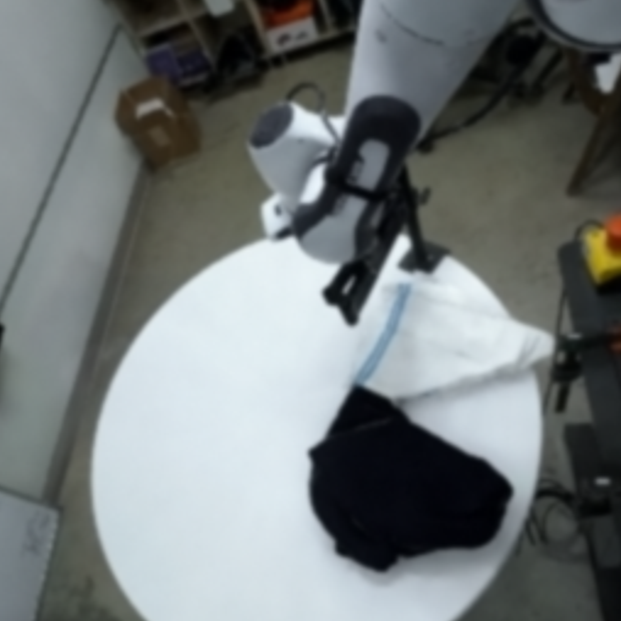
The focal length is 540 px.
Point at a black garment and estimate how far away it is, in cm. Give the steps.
Location: (380, 495)
Edge pixels: (313, 445), (476, 548)
Apparent size = sqrt((476 - 313)^2 + (548 - 445)^2) = 193 px
Real size: about 28.3 cm
Distance = focal length * real size / apparent size = 540 * 28.3 / 193 = 79.2 cm
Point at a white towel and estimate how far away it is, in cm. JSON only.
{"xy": [436, 358], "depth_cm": 97.9}
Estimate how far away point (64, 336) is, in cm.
216.4
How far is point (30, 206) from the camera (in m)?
2.074
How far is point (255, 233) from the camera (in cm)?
240.0
